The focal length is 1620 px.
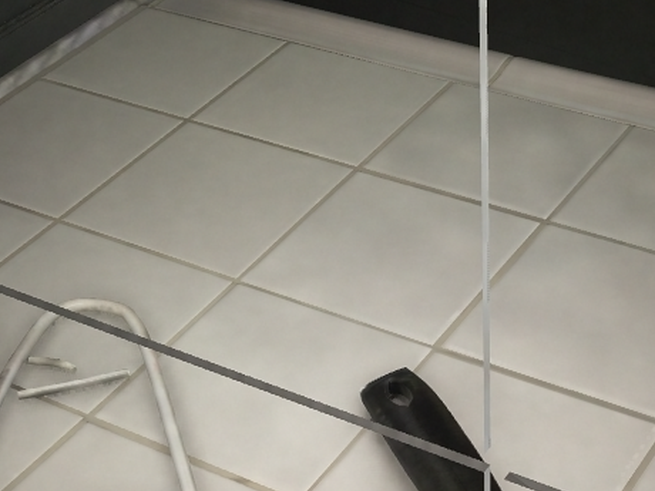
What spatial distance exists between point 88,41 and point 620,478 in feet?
1.591

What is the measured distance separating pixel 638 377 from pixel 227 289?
0.199 m

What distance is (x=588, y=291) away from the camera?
0.745m

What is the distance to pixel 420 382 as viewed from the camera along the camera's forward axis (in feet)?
2.205

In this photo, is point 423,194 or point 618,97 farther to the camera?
point 618,97

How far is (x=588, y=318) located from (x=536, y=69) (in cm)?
23.0

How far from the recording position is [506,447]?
2.170 feet

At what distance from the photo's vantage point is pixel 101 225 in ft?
2.685

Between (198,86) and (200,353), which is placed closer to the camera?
(200,353)

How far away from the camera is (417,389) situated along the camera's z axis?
66.6 centimetres

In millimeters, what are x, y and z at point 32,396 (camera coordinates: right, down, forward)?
(-128, 66, 706)

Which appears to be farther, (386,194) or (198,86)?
(198,86)

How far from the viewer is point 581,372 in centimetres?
69.7

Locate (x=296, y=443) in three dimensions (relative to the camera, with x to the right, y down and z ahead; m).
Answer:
(-0.013, 0.082, 0.673)

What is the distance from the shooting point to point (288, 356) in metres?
0.721

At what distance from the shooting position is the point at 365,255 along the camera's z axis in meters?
0.781

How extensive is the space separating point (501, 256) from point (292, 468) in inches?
6.76
